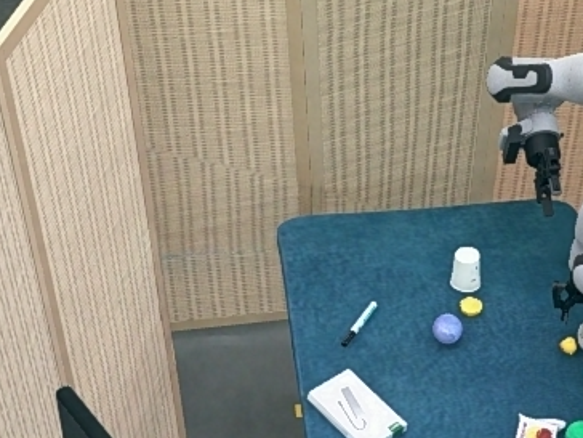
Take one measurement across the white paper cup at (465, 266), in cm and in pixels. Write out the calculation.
Real size ≈ 9.9 cm
Opposite edges: (465, 247), (465, 292)
Apparent size = 292 - 247 = 45 px
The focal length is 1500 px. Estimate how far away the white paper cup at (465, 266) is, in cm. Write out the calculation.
Depth = focal length × real size / apparent size = 1500 × 9.9 / 45 = 330.0 cm
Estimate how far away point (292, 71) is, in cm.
368.1
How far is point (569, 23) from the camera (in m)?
3.823
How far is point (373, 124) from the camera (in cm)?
389.4
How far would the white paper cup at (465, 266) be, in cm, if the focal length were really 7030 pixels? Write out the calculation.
Depth = focal length × real size / apparent size = 7030 × 9.9 / 45 = 1546.6 cm
